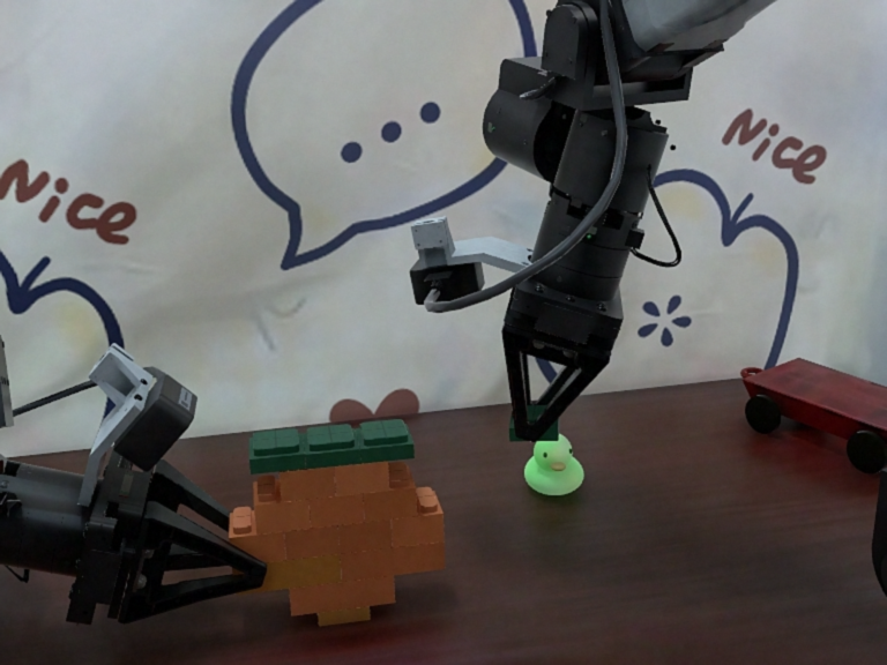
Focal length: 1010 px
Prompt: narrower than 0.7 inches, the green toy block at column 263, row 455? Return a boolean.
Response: False

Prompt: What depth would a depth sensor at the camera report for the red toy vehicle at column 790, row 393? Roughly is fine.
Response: About 33 inches.

